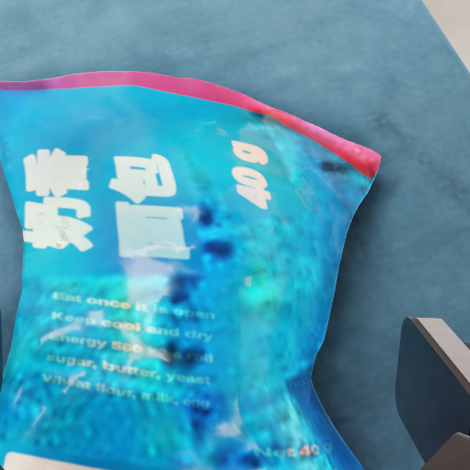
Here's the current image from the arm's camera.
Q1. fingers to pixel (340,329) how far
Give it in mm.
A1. ~70 mm

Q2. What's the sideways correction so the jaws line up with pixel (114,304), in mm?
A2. left: 20 mm

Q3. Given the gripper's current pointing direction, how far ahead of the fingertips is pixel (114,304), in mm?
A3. ~12 mm

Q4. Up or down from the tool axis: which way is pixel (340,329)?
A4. down

